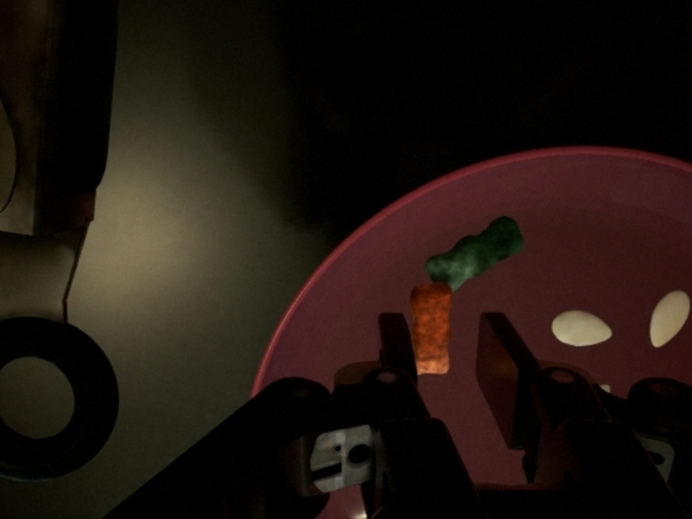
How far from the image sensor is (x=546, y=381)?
0.120m

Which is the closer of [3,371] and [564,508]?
[564,508]

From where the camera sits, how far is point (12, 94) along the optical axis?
65mm

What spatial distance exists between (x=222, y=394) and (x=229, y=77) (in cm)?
10.0

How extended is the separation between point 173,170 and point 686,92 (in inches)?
6.13

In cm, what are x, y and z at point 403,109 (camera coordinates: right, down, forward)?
(1.7, -4.5, 16.9)

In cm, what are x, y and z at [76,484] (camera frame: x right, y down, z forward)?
(-9.2, 7.7, 19.3)

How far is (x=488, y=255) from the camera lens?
16.8 cm

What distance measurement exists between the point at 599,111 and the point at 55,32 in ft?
0.502

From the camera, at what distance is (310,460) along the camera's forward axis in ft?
0.373

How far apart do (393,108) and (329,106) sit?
0.062 feet

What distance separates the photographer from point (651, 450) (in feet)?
0.374

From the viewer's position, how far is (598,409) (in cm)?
11.0

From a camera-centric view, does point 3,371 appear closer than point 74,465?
No

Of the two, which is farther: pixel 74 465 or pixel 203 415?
pixel 203 415

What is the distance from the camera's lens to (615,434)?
0.095 m

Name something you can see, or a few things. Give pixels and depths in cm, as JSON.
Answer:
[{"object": "pumpkin seed", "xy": [563, 329], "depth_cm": 17.7}, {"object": "orange sweet", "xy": [434, 351], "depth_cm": 17.2}, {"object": "green sweet", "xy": [469, 263], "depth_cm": 16.7}]

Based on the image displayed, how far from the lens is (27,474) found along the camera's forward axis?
79mm
